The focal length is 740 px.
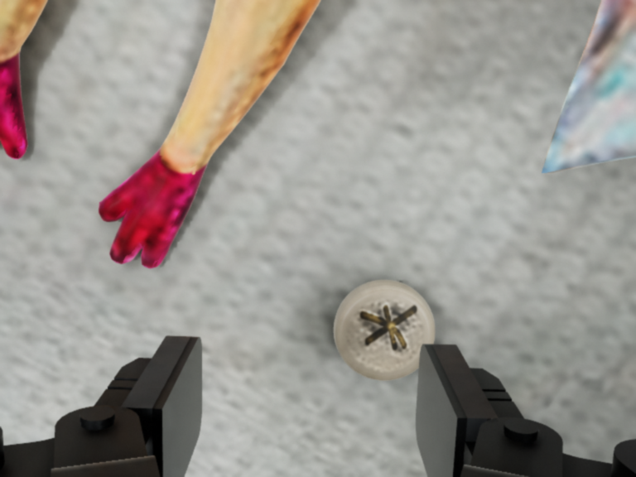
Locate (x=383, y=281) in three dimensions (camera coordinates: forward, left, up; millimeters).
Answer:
(191, -17, -11)

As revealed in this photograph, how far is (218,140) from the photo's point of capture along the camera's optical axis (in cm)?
17.9

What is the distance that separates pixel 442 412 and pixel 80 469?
65 mm

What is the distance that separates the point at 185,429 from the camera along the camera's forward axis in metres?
0.137

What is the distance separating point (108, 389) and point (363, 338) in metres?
0.075

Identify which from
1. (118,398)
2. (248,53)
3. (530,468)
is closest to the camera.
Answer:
(530,468)

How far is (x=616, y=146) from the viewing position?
0.440 ft

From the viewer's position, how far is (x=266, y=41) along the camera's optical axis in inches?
6.59

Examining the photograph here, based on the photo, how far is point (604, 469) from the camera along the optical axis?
0.110m

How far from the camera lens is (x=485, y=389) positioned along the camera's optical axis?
0.138 m

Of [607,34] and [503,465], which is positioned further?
[607,34]

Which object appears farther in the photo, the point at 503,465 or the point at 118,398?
the point at 118,398

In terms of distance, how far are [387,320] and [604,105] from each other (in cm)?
7.8

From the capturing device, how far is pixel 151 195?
0.183 m

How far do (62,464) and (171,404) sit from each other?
0.093 ft

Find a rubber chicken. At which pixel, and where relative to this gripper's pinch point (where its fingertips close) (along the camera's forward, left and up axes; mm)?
[230,71], offset (19, 18, 70)

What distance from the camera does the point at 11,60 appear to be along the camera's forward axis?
17.6 centimetres

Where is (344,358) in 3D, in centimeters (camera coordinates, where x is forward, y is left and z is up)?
(19.1, -0.7, -3.1)
